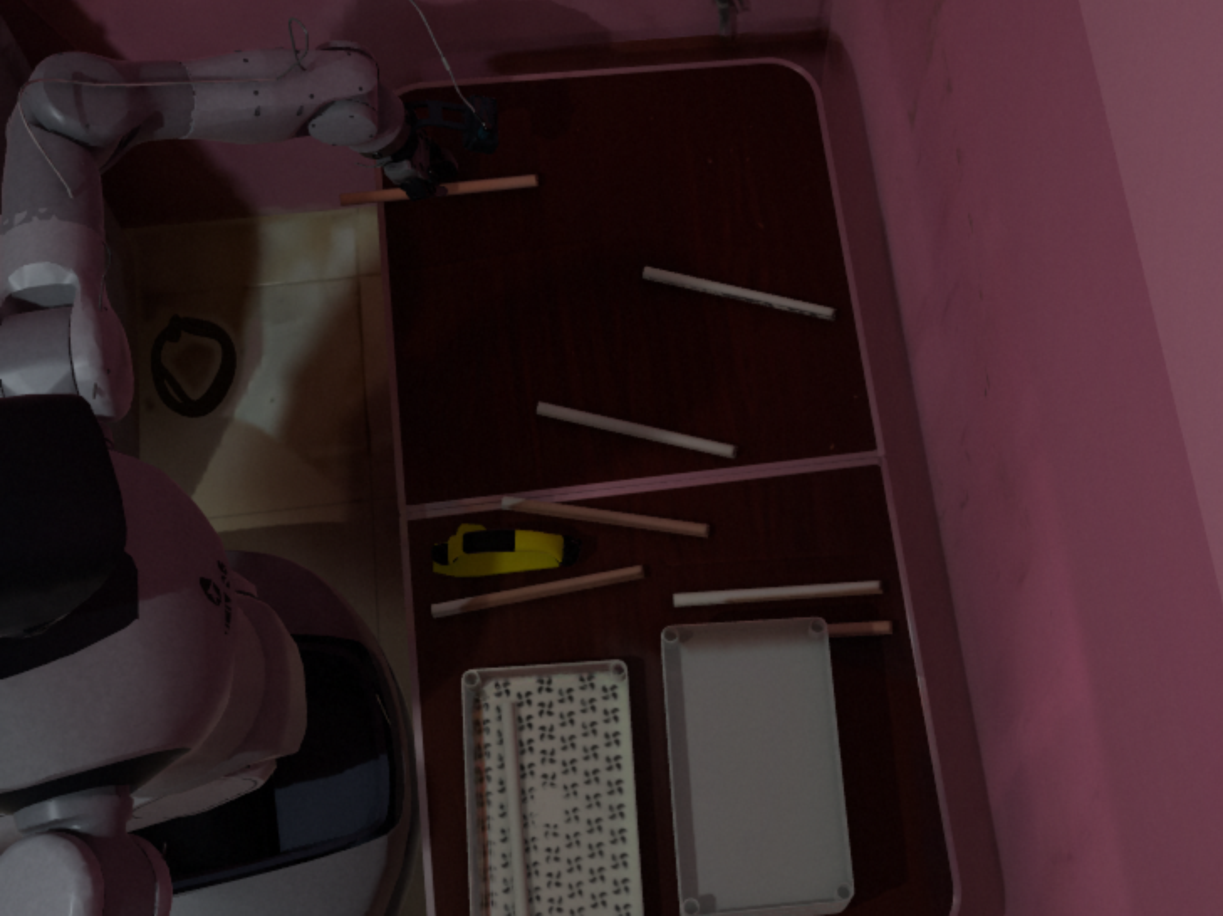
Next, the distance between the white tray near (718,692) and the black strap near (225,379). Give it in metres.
~1.21 m

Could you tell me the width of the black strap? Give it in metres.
~0.13 m

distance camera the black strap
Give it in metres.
~2.88 m

